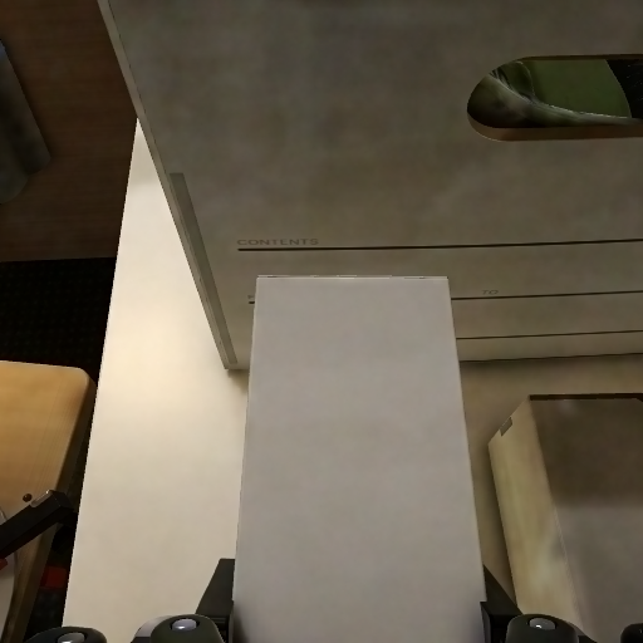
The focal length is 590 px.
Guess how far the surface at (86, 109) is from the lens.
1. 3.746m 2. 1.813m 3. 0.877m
3.
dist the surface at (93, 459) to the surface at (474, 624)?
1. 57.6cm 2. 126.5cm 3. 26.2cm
3.
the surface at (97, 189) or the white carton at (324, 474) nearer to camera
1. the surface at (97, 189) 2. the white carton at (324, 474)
2.
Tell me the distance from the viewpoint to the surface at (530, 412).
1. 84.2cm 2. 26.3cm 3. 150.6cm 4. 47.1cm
2.
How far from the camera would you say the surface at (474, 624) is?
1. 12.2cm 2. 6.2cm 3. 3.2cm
1.
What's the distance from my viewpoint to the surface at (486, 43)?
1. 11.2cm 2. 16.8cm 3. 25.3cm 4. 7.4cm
2.
